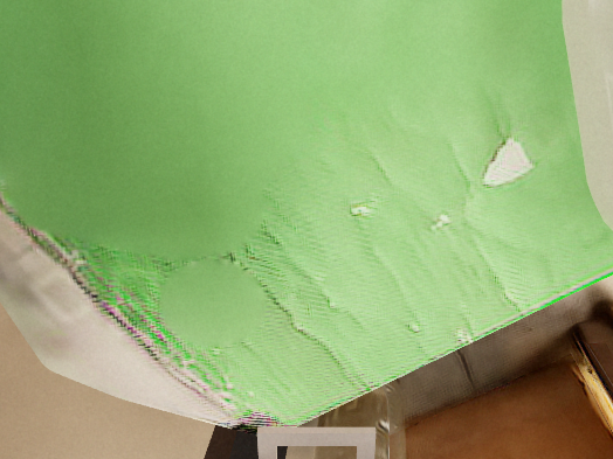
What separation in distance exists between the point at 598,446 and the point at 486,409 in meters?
0.159

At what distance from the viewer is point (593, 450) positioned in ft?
2.183

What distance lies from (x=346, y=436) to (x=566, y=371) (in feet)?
2.522

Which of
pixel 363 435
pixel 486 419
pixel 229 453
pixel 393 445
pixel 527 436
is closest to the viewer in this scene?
pixel 363 435

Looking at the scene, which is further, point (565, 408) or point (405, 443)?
point (405, 443)

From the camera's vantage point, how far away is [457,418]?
2.686 feet

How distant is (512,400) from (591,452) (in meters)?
0.135

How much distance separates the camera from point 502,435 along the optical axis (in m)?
0.754

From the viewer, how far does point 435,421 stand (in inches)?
33.00

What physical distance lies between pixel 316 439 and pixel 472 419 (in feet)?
2.518

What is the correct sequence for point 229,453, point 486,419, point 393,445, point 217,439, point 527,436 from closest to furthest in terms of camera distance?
point 229,453, point 217,439, point 527,436, point 486,419, point 393,445

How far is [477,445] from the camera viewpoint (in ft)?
2.499

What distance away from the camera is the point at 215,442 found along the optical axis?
53.4cm

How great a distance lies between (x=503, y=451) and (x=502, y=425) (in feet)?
0.129

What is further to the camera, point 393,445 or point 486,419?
point 393,445

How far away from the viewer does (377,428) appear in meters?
0.749

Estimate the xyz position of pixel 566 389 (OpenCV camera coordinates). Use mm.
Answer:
(295, 182, 757)

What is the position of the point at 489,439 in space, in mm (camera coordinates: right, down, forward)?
(205, 236, 759)

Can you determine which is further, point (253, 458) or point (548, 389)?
point (548, 389)

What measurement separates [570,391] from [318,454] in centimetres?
28.9

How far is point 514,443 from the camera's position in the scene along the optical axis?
734 mm

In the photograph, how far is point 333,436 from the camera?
0.087 metres

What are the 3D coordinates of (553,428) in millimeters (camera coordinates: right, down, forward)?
(265, 213, 720)
